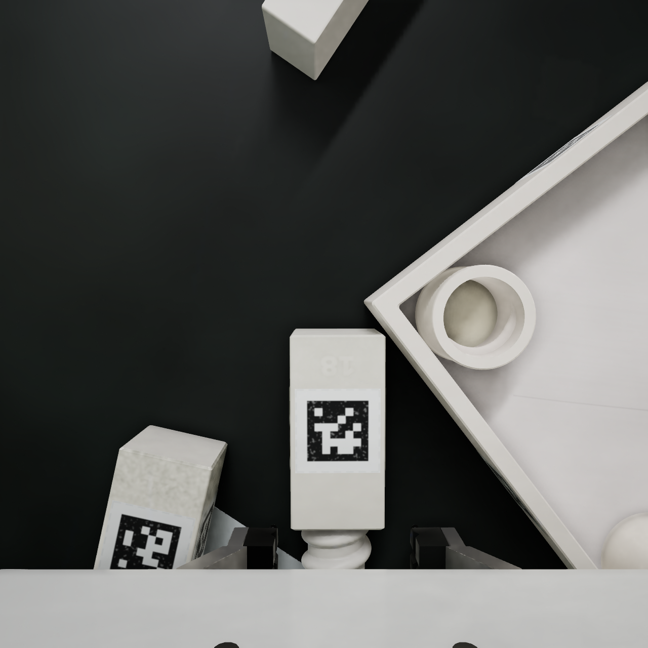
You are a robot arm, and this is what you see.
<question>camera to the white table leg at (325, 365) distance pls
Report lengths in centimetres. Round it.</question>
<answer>17</answer>
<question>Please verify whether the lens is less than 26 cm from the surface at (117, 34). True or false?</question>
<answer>true</answer>
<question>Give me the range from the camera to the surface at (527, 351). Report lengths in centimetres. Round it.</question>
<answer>19</answer>
